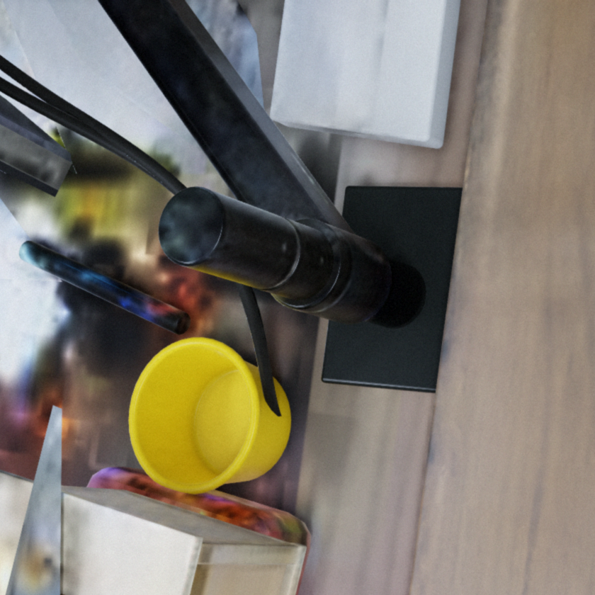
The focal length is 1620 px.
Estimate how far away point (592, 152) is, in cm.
74.1
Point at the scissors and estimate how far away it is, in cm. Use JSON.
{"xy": [37, 542], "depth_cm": 76.4}
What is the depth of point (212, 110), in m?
0.830
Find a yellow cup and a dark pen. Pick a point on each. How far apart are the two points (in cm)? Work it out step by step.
Yellow cup: at (212, 436), depth ≈ 92.8 cm
Dark pen: at (95, 284), depth ≈ 97.5 cm
Difference across the image ≈ 11.5 cm
Depth difference = 97.5 − 92.8 = 4.7 cm
Straight-line distance = √(difference across the image² + depth difference²) = √(11.5² + 4.7²) = 12.4 cm
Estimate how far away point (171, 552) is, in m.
0.733
